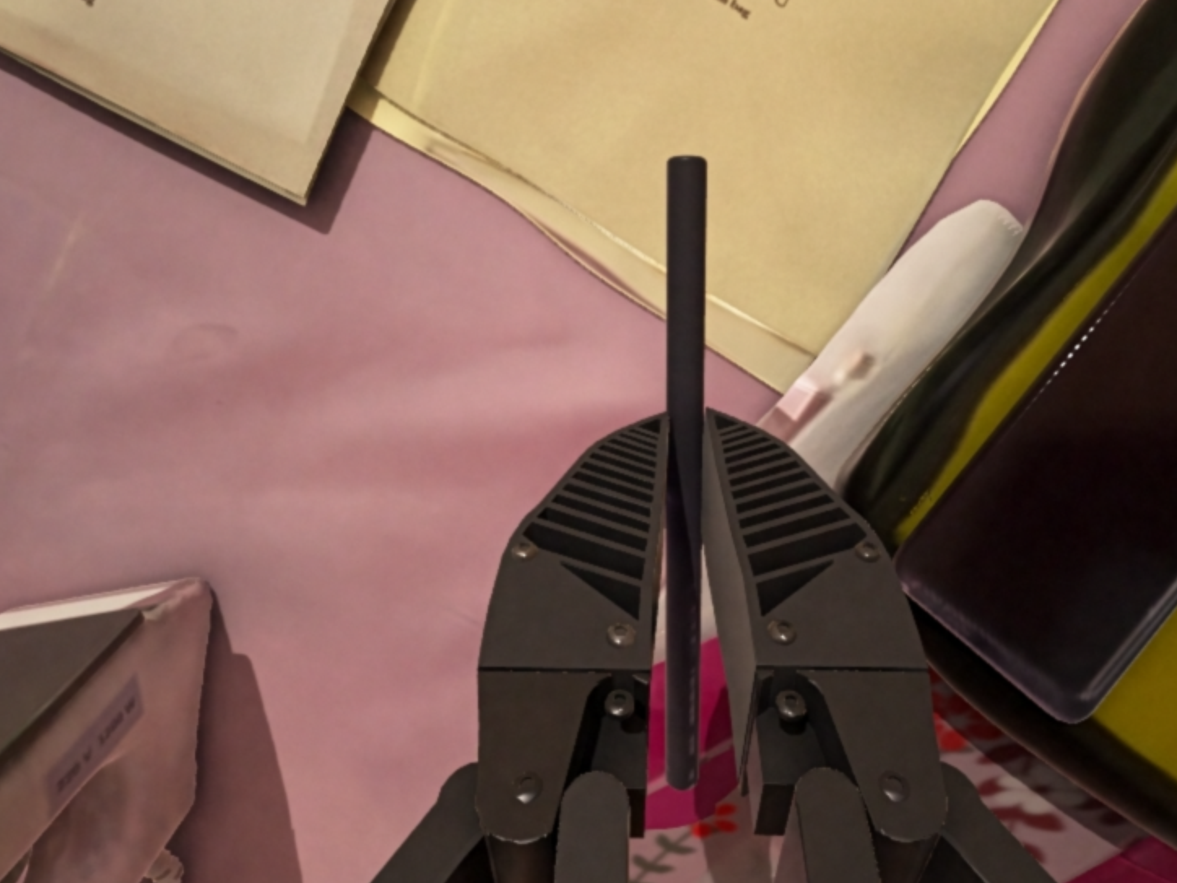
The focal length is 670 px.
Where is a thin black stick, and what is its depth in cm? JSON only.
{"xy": [690, 290], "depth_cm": 13.3}
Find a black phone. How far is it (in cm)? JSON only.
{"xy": [1023, 547], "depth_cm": 21.9}
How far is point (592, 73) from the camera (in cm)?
27.9
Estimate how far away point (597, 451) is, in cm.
12.6
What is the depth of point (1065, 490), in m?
0.218
